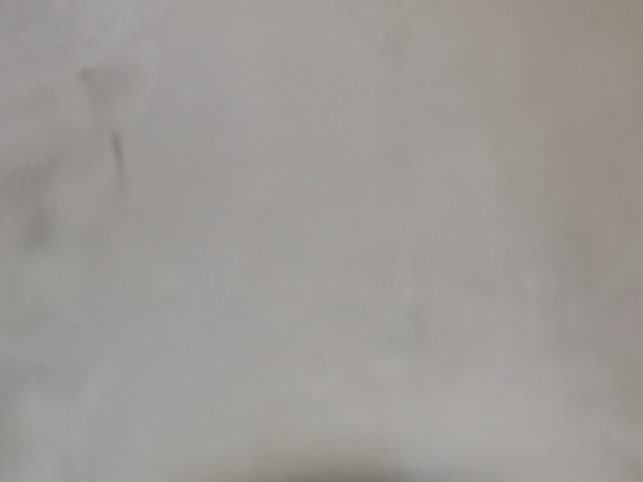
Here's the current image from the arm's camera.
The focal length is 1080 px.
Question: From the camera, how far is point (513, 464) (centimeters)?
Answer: Approximately 21.7 cm.

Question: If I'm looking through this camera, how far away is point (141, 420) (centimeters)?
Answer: Roughly 20.9 cm from the viewpoint.

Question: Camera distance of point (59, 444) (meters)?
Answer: The depth is 0.206 m.

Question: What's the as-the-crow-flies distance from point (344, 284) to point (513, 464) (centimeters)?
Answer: Best guess: 5.0 cm.

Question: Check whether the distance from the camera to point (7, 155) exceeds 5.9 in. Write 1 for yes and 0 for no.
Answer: 1

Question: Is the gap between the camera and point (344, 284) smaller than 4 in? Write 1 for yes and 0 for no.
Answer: 0

